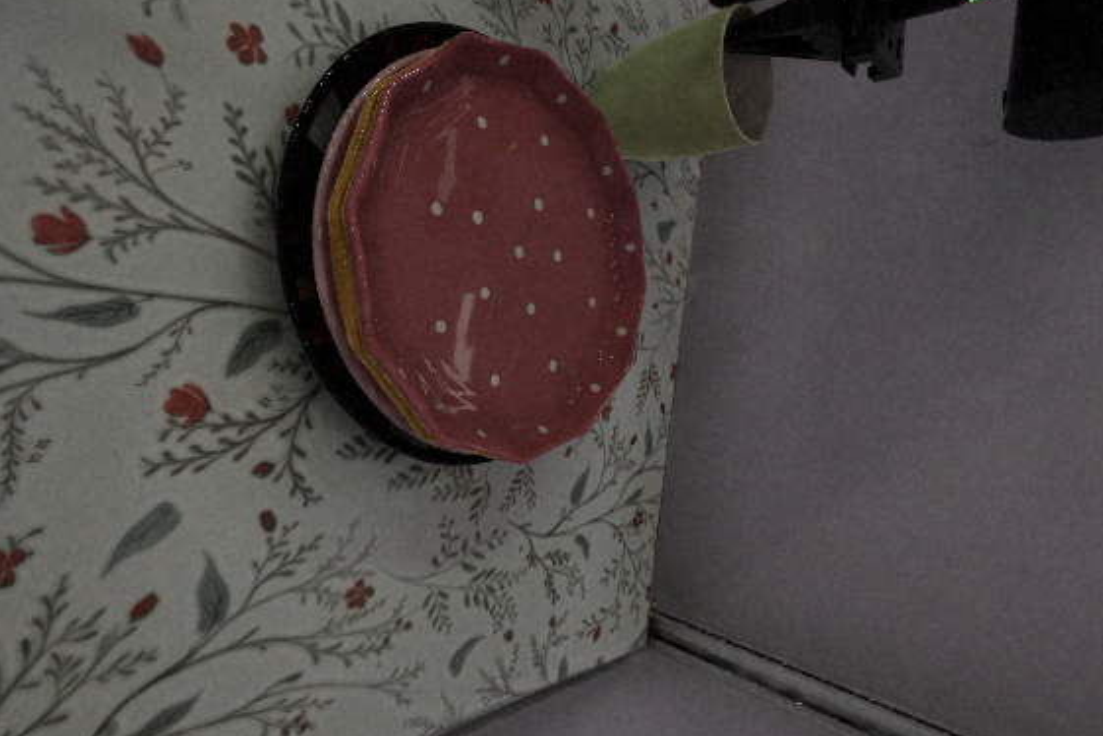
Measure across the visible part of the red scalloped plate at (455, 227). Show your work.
True size ~ 19.6 cm
Edges: (462, 31), (529, 462)
Size in pixels = sqrt((529 - 462)**2 + (462 - 31)**2) = 436 px
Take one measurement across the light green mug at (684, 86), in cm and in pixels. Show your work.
True size ~ 7.9 cm
Edges: (663, 33), (711, 153)
Size in pixels = sqrt((711 - 663)**2 + (153 - 33)**2) = 129 px
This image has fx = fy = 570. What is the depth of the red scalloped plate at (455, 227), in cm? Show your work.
Depth = focal length * true size / size in pixels = 570 * 19.6 / 436 = 25.6 cm
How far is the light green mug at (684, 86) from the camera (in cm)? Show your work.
Depth = focal length * true size / size in pixels = 570 * 7.9 / 129 = 34.9 cm
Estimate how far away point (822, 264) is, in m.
0.501
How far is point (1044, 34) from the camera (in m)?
0.236
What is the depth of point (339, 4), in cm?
26.3
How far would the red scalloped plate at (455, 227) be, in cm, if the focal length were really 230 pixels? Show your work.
Depth = focal length * true size / size in pixels = 230 * 19.6 / 436 = 10.3 cm
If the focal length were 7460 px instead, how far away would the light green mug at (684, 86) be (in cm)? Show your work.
Depth = focal length * true size / size in pixels = 7460 * 7.9 / 129 = 456.9 cm
